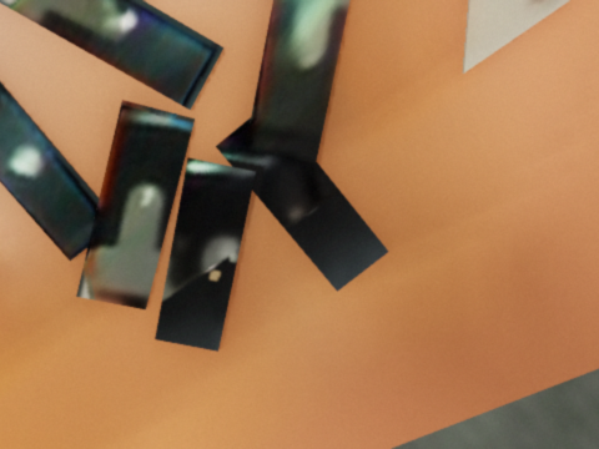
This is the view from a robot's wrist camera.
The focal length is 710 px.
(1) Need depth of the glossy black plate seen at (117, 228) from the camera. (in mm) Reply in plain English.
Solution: Estimated at 216 mm.
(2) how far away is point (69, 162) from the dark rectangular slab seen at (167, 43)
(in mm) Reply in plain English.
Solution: The distance is about 47 mm.
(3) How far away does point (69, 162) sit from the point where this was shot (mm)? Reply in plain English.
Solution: About 213 mm.
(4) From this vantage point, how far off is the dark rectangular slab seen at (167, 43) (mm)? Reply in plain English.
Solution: Roughly 206 mm from the viewpoint.
